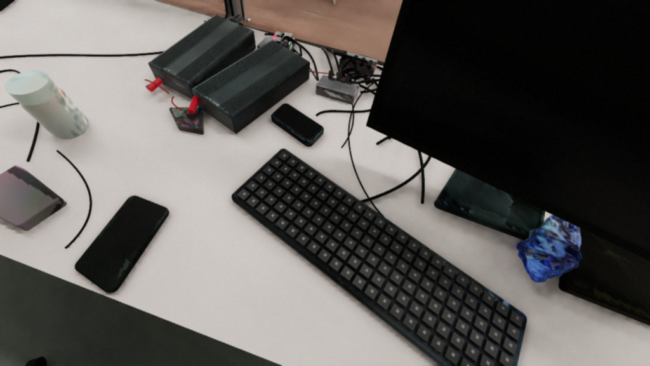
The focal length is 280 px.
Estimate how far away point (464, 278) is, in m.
0.44
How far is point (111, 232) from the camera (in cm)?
43.9
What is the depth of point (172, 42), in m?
0.72
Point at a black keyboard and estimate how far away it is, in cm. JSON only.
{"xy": [428, 295], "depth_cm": 42.5}
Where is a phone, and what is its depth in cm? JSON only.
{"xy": [107, 257], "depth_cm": 41.9}
